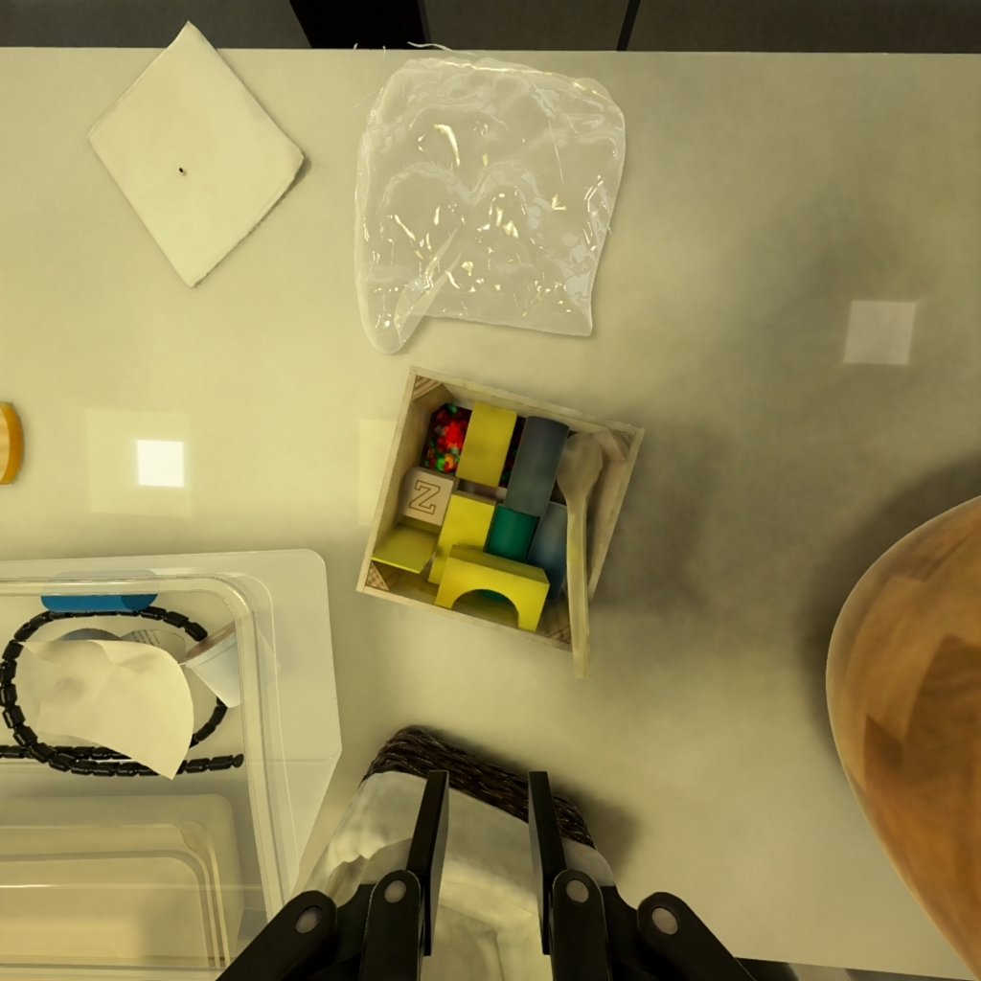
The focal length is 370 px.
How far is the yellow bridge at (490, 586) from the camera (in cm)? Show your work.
Real span ≈ 6.0 cm
Edge pixels: (443, 573), (544, 601)
Apparent span = √((544 - 443)² + (601 - 573)²) = 105 px
Distance from the camera = focal length · real span / apparent span = 370 · 6.0 / 105 = 21.1 cm
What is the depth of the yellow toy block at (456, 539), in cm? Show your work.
Real span ≈ 2.9 cm
Edge pixels: (440, 535), (483, 547)
Apparent span = √((483 - 440)² + (547 - 535)²) = 45 px
Distance from the camera = focal length · real span / apparent span = 370 · 2.9 / 45 = 23.8 cm
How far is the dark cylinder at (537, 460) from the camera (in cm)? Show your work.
Real span ≈ 6.0 cm
Edge pixels: (523, 513), (549, 418)
Apparent span = √((549 - 523)² + (513 - 418)²) = 98 px
Distance from the camera = focal length · real span / apparent span = 370 · 6.0 / 98 = 22.7 cm
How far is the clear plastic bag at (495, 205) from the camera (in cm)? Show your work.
Real span ≈ 16.2 cm
Edge pixels: (355, 205), (614, 205)
Apparent span = 614 - 355 = 259 px
Distance from the camera = focal length · real span / apparent span = 370 · 16.2 / 259 = 23.1 cm
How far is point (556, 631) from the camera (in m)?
0.212
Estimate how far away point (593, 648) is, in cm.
27.4
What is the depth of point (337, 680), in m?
0.285
